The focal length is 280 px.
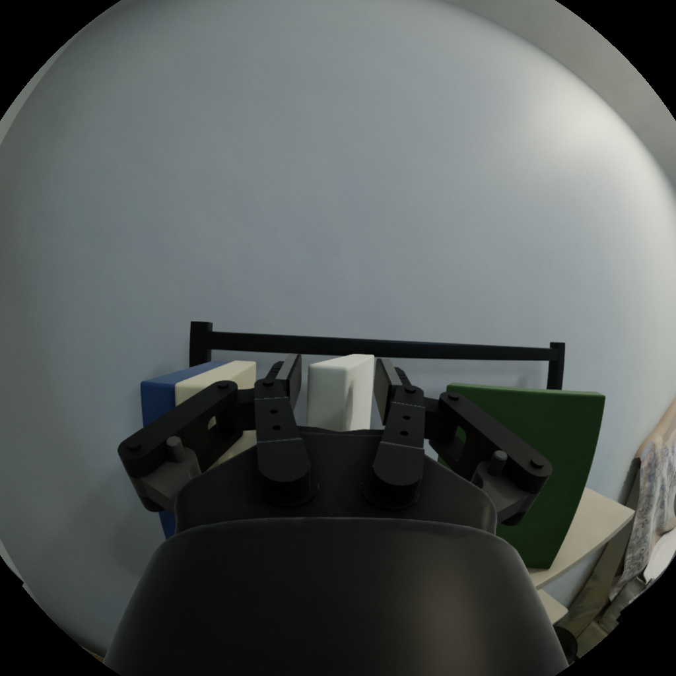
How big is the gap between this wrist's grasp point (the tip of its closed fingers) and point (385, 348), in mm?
161

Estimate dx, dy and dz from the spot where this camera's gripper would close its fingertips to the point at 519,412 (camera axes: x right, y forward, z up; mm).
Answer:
(148, 32, -40)

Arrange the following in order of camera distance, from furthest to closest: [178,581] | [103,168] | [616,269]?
[616,269]
[103,168]
[178,581]

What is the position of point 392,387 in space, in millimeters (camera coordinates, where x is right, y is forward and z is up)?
(24, 121, -22)

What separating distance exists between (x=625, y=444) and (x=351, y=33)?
4.312 ft

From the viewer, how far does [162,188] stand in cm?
31.3

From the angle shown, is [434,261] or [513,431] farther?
[434,261]

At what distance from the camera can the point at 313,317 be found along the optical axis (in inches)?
13.52

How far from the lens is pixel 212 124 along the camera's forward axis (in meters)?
0.32

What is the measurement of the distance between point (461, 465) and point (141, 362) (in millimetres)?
386

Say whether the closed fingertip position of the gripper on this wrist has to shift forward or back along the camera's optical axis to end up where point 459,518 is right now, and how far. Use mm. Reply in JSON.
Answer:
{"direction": "back", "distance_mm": 103}

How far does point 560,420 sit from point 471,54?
2.859 ft

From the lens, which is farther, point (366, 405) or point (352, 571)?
point (366, 405)

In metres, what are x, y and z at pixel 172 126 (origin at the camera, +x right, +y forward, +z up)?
(-0.279, 0.310, 0.356)

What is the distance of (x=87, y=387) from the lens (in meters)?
0.30

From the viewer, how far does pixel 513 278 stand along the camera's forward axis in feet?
1.26

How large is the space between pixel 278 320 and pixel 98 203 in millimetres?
380

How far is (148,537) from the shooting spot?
30.6 centimetres

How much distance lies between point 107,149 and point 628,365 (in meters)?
1.29

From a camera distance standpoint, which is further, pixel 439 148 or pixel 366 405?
pixel 439 148

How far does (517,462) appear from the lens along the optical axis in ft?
0.22

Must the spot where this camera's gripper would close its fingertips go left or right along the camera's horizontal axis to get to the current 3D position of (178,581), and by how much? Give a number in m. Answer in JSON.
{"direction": "left", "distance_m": 0.018}

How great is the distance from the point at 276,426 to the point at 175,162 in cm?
44.4

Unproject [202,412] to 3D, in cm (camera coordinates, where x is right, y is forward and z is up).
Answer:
(-4.7, 8.6, -2.6)

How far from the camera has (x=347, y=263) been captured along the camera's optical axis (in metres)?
0.35

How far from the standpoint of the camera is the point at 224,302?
0.33 m

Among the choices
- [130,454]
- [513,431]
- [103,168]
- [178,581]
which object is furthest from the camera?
[103,168]
